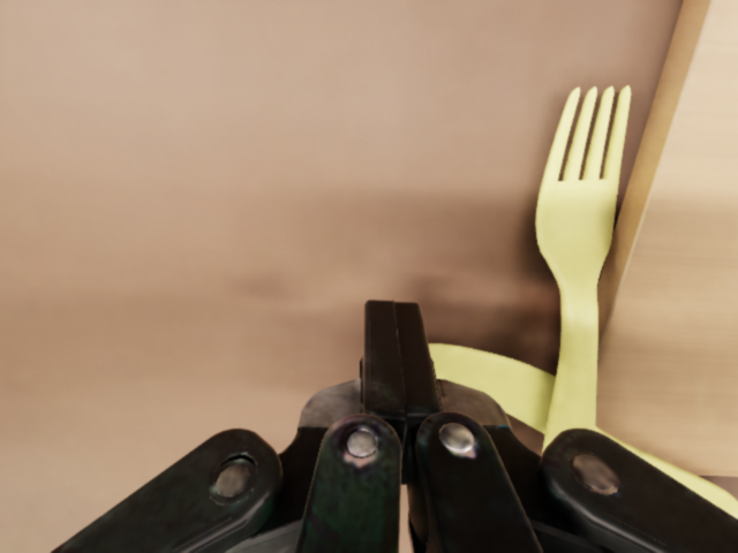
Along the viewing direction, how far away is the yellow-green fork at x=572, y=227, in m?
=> Depth: 0.122 m.
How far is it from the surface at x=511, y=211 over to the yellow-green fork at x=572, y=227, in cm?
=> I'd say 2.1 cm.
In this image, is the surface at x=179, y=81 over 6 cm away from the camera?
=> Yes.
